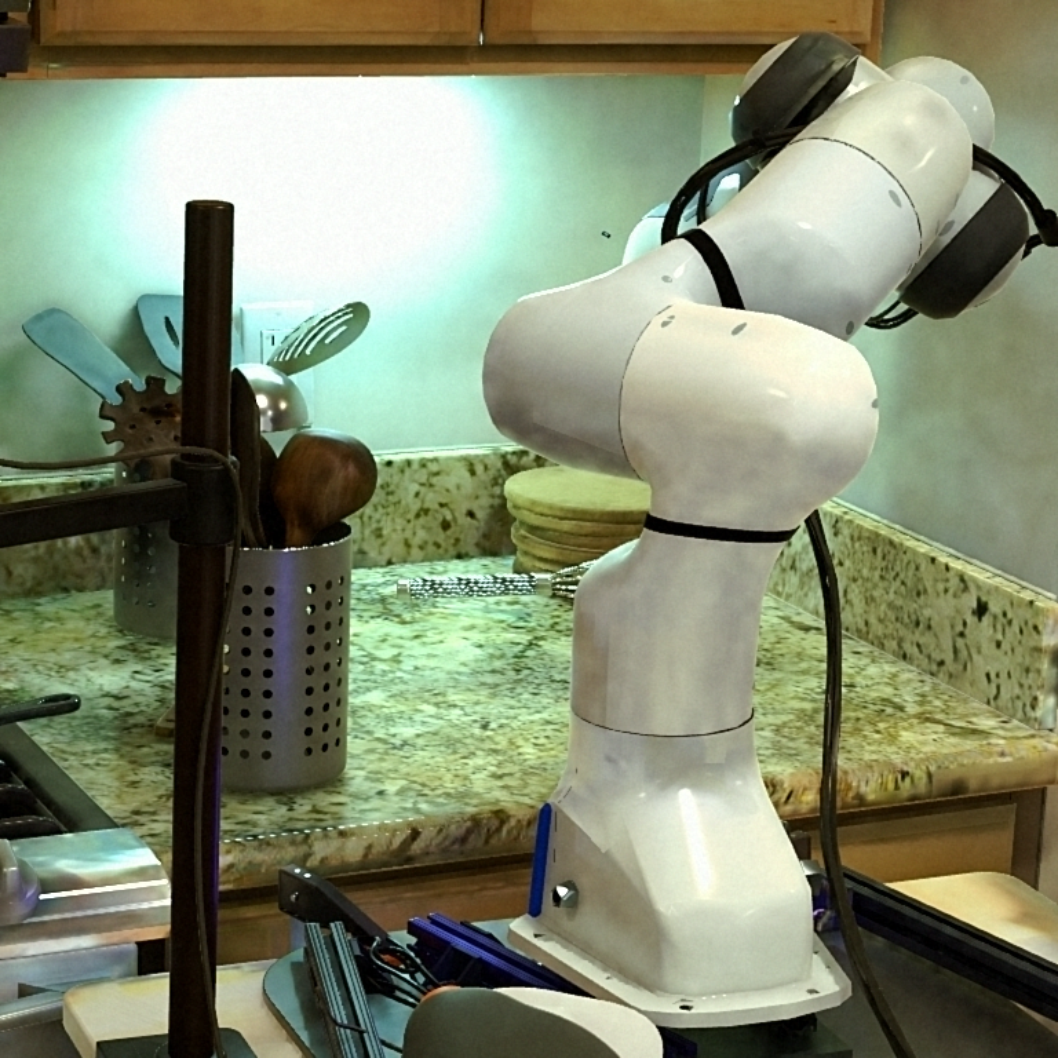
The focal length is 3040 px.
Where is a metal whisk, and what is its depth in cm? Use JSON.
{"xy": [413, 587], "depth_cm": 257.7}
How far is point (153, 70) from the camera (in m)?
2.256
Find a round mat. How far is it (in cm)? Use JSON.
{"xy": [542, 546], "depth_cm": 267.2}
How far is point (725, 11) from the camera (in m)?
2.432
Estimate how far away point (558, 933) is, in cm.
182.4
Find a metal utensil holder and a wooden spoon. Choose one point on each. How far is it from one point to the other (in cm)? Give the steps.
Metal utensil holder: at (274, 761), depth ≈ 214.1 cm
Wooden spoon: at (321, 469), depth ≈ 217.4 cm
Offset across the image ≈ 20.9 cm
Depth offset = 217.4 - 214.1 = 3.3 cm
Total distance = √(offset across the image² + depth offset²) = √(20.9² + 3.3²) = 21.2 cm
